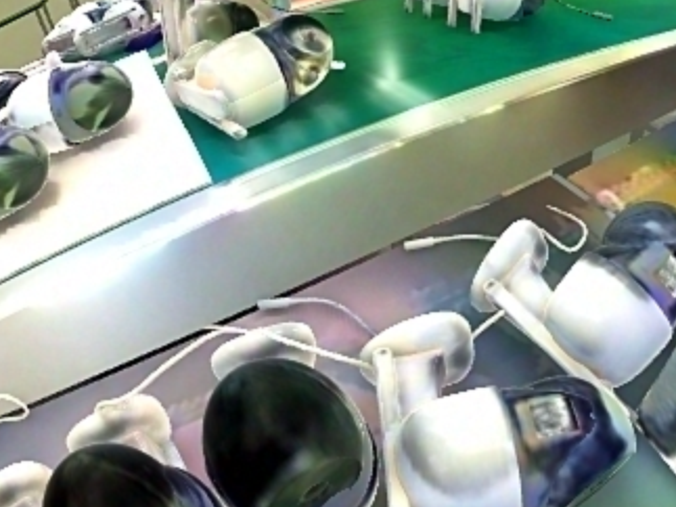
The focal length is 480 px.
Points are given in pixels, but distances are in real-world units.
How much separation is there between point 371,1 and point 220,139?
1.556 feet

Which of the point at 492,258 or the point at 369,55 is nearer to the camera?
the point at 492,258

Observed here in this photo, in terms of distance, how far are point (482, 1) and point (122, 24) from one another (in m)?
0.66

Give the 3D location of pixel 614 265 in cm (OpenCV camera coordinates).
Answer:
(17.4, 0.7, 27.1)

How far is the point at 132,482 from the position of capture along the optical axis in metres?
0.17

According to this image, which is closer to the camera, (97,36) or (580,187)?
(580,187)

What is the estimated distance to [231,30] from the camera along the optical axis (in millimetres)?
581

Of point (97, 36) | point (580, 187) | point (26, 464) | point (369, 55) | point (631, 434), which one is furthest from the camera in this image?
point (97, 36)

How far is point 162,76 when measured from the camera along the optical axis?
634 mm

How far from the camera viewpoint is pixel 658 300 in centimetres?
25.5

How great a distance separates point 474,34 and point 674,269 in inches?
16.55

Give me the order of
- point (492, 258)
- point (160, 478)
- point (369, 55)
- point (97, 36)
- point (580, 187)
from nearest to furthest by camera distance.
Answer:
point (160, 478)
point (492, 258)
point (580, 187)
point (369, 55)
point (97, 36)

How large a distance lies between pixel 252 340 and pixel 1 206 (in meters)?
0.25

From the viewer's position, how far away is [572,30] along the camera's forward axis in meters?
0.55

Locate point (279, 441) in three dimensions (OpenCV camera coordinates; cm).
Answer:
(-2.2, 7.1, 17.3)

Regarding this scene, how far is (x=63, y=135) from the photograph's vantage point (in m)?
0.41

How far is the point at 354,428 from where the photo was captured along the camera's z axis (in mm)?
197

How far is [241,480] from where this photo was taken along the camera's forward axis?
0.17m

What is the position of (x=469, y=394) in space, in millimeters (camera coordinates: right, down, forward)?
(72, 76, 248)

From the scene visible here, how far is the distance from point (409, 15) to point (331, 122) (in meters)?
0.34

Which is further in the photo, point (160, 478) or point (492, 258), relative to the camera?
point (492, 258)

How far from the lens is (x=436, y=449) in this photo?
0.728ft
